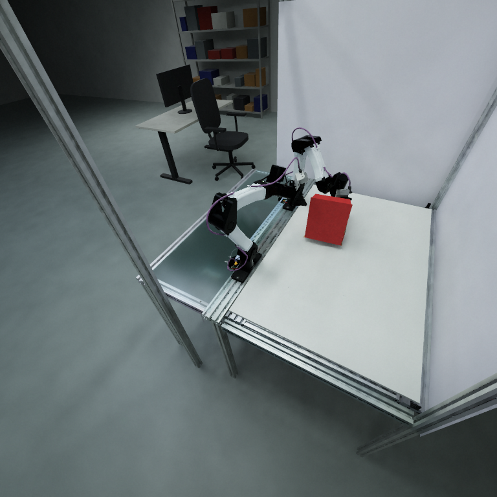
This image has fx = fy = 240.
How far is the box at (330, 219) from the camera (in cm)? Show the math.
Real size ≈ 18.5 cm
Edge pixels: (308, 214), (347, 223)
Apparent size = sqrt((347 - 308)^2 + (223 - 214)^2) = 40 px
Distance from the camera = focal length * real size / apparent size = 240 * 18.5 / 40 = 111.0 cm
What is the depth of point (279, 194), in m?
1.064
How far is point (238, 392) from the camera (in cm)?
148.4
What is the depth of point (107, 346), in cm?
175.5
